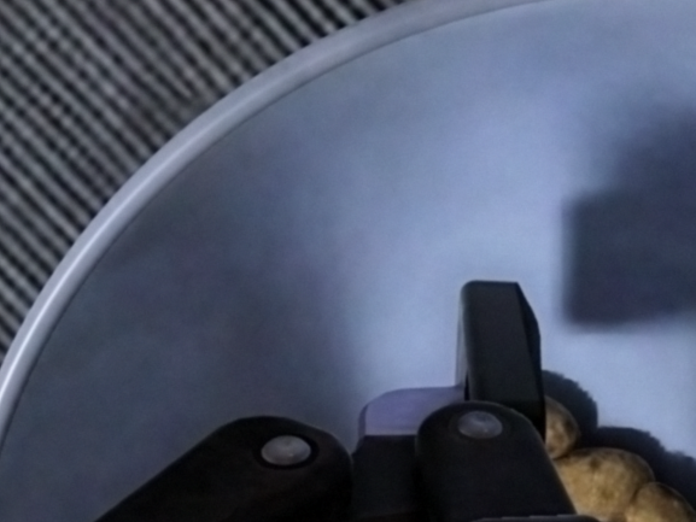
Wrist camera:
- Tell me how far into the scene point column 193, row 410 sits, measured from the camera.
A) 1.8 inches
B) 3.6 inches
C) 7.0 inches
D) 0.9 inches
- C)
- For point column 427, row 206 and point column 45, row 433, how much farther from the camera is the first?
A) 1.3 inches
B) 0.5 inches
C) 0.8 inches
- A)
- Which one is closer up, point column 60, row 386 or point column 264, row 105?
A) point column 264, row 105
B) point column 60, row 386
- A)
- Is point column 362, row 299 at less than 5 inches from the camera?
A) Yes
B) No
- B)
